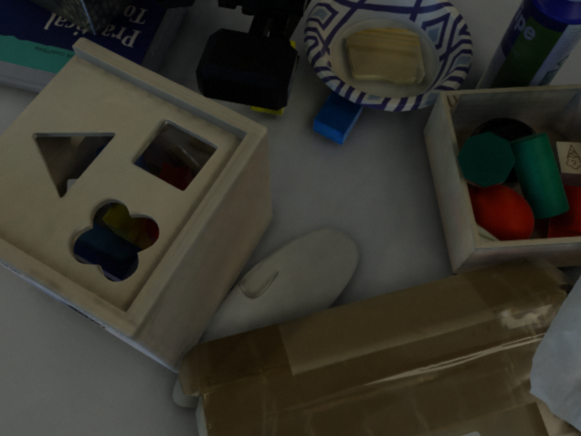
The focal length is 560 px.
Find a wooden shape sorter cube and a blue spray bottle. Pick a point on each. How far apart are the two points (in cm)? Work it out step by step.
Wooden shape sorter cube: at (87, 112), depth ~ 34.5 cm
Blue spray bottle: at (532, 30), depth ~ 40.6 cm
Offset across the image ~ 30.6 cm
Depth offset = 40.6 - 34.5 = 6.1 cm
Distance = sqrt(offset across the image**2 + depth offset**2) = sqrt(30.6**2 + 6.1**2) = 31.2 cm
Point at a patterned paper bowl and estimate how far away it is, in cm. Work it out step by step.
Pixel: (345, 15)
Edges: (304, 43), (472, 43)
Apparent size = 472 - 304 = 168 px
True size ~ 14.9 cm
Distance from the camera = focal length * true size / apparent size = 560 * 14.9 / 168 = 49.7 cm
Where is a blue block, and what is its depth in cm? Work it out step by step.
Pixel: (341, 115)
Edges: (320, 109), (353, 126)
Apparent size = sqrt((353 - 320)**2 + (126 - 109)**2) = 37 px
True size ~ 3.3 cm
Distance from the camera = focal length * true size / apparent size = 560 * 3.3 / 37 = 49.9 cm
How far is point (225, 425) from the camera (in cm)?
33.1
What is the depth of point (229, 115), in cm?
33.4
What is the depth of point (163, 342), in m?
0.327
